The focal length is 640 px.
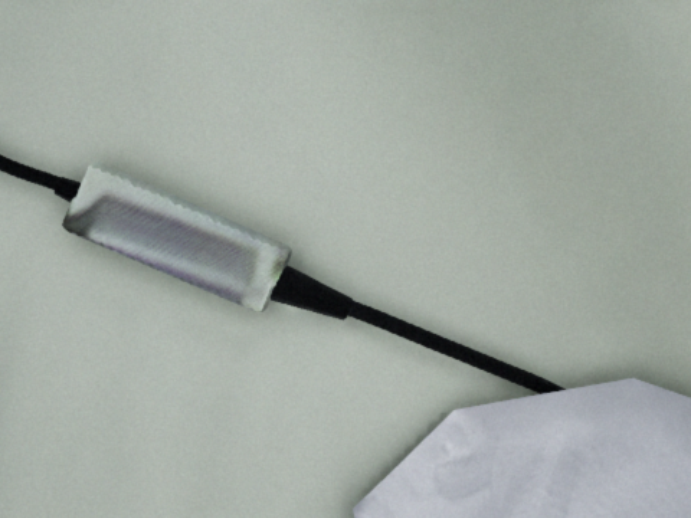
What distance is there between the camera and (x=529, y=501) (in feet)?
0.796

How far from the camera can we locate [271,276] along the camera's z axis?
233mm

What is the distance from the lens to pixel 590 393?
0.256 meters

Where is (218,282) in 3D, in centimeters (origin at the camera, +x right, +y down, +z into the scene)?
(-4.6, 0.9, 23.0)

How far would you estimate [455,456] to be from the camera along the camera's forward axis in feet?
0.786

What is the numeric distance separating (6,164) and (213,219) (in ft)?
0.250

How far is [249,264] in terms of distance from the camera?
232 mm

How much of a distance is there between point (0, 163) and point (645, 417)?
0.837ft

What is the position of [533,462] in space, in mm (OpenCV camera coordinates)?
(69, 75, 242)

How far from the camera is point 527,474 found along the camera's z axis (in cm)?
24.2

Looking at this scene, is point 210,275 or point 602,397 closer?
point 210,275

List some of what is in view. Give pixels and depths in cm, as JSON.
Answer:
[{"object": "black cable", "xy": [157, 219], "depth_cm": 22.6}]

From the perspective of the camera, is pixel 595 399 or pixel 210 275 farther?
pixel 595 399

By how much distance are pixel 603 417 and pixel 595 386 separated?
0.014m

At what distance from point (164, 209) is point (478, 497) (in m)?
0.155

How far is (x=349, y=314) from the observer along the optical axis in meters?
0.246

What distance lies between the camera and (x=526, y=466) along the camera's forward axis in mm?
242
